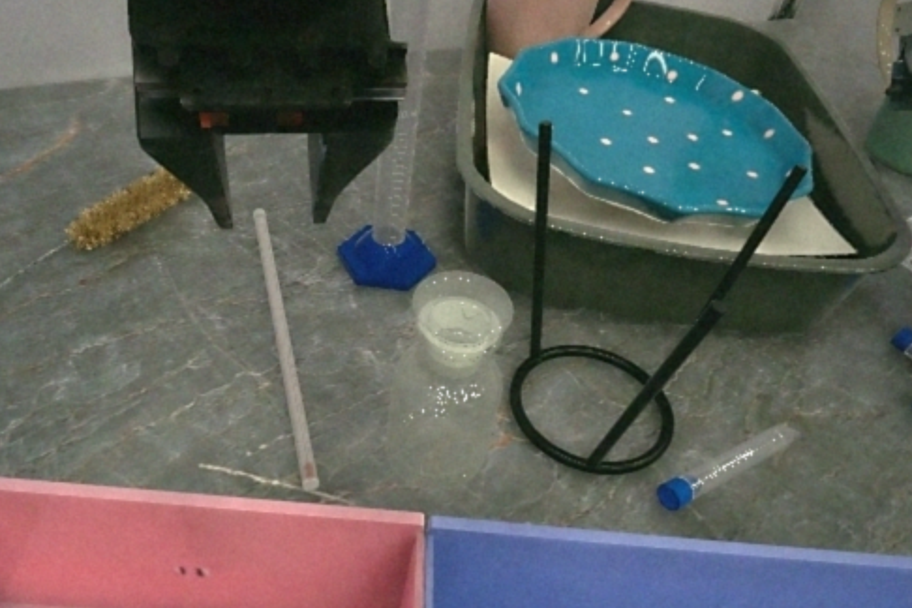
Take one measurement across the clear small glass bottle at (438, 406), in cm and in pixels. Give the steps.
True size: about 4.4 cm
Edge pixels: (390, 397), (495, 418)
Apparent size = sqrt((495 - 390)^2 + (418 - 397)^2) = 107 px
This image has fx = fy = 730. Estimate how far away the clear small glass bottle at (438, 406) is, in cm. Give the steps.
Distance = focal length * true size / apparent size = 730 * 4.4 / 107 = 30.0 cm
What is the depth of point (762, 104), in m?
0.494
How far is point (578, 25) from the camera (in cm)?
54.3
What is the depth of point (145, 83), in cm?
21.0
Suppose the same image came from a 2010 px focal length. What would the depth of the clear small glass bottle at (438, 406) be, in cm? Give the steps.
Distance = focal length * true size / apparent size = 2010 * 4.4 / 107 = 82.7 cm
